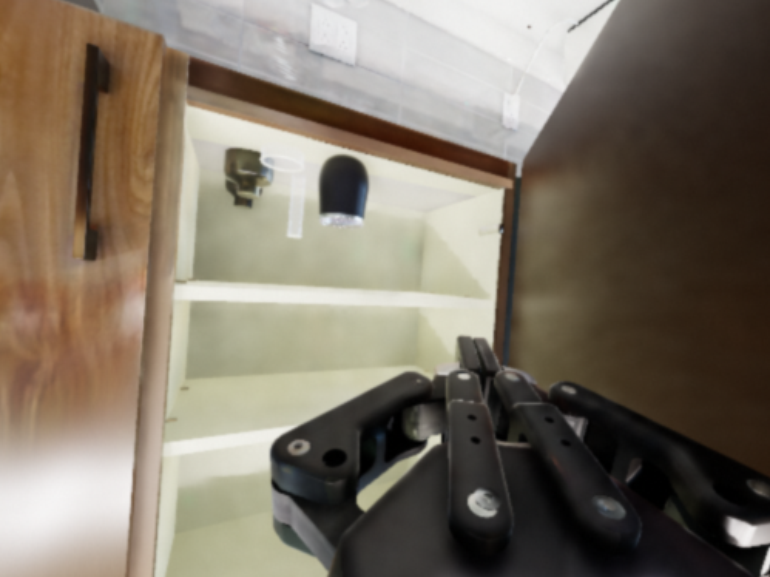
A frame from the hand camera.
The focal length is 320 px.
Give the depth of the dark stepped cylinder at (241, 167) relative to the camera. From the lens, the dark stepped cylinder at (241, 167) is about 54.9 cm away.
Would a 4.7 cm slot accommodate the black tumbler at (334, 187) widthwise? No.
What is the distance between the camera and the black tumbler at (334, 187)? The distance from the camera to the black tumbler at (334, 187) comes out to 52.8 cm.
